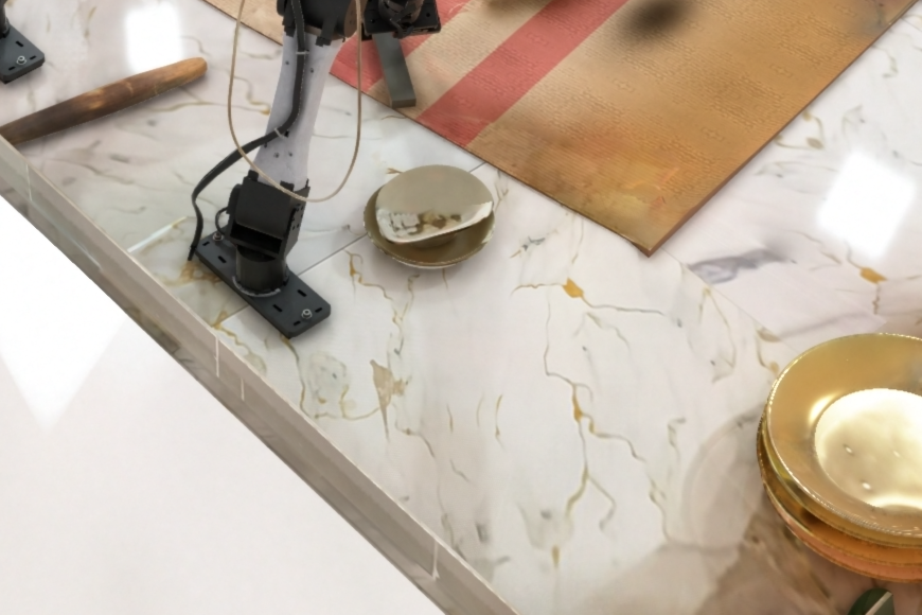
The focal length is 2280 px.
The dark bar has a depth from the camera of 3.14 metres.
The real-world width of the shallow round dish located at (463, 204) is close to 0.11 metres.
From where the picture was taken, the shallow round dish located at (463, 204) is about 2.94 metres away.
